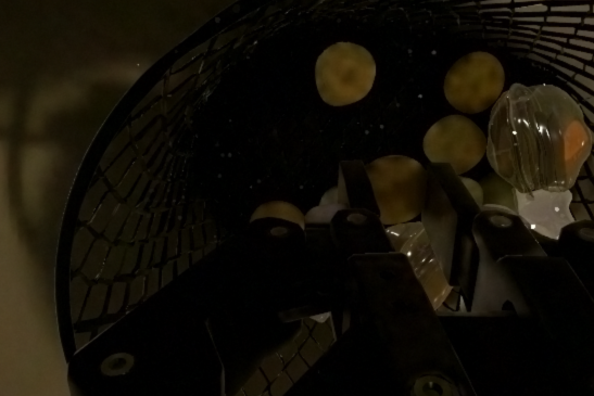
**Is the gripper's aim off the yellow-tan disc at [352, 82] by no more than 1 centimetre? Write 1 for yes and 0 for no.**
0

**Camera view: the yellowish disc at [479, 88] left or right of the gripper?**
Right.

**In the wrist-mounted camera's frame, is an up or a down shift needed to point at the black wire basket at [213, 98]?**
Up.

